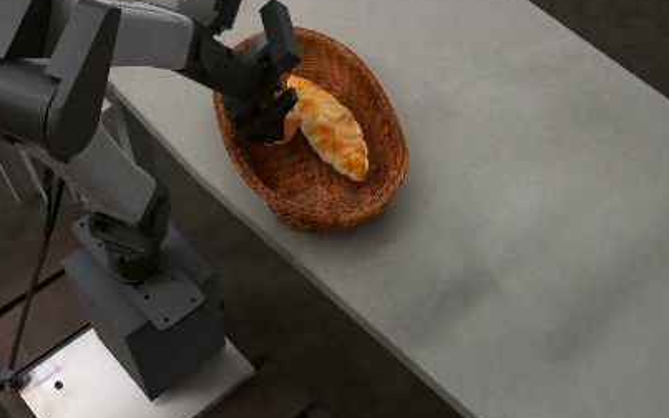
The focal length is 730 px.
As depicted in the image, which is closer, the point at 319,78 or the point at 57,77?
the point at 57,77

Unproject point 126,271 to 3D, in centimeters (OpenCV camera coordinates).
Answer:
(-25.2, 7.6, 89.7)

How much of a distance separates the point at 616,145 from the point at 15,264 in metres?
0.983

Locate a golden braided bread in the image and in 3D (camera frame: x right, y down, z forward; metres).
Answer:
(321, 113), at (-0.019, -0.135, 1.054)

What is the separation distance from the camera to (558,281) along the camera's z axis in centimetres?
97.8

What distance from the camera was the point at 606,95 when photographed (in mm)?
1181

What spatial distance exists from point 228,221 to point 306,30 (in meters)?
0.890

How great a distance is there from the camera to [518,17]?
4.159 feet

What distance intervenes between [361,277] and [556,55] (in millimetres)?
549

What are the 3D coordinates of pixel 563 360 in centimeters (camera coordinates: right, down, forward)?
(29.1, 19.3, 91.3)

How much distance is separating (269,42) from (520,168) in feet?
1.390

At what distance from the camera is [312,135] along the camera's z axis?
104.2 cm

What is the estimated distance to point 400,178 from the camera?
983 mm

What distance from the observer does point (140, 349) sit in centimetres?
94.2

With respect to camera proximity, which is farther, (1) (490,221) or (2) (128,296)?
(1) (490,221)

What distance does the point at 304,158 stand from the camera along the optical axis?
1054mm

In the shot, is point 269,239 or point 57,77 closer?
point 57,77

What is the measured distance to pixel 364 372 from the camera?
1.721 meters
